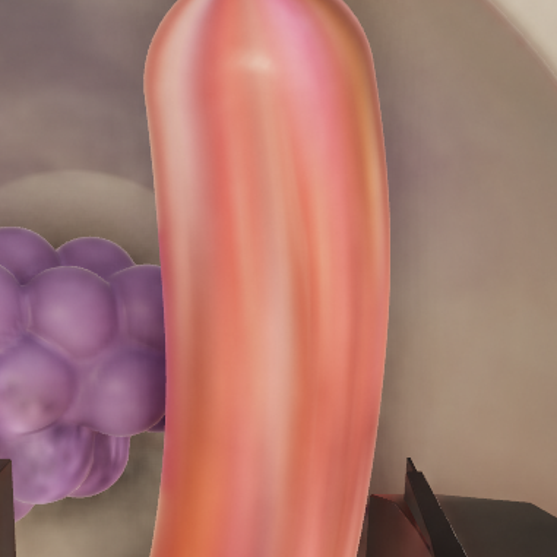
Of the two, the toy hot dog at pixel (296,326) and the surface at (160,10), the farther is the surface at (160,10).
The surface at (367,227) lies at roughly 0.127 m from the camera.
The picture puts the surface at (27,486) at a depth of 0.148 m.
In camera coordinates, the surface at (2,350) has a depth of 0.142 m.
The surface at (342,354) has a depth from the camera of 0.129 m.
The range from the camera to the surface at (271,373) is 0.128 m.
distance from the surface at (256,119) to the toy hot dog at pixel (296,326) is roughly 0.023 m
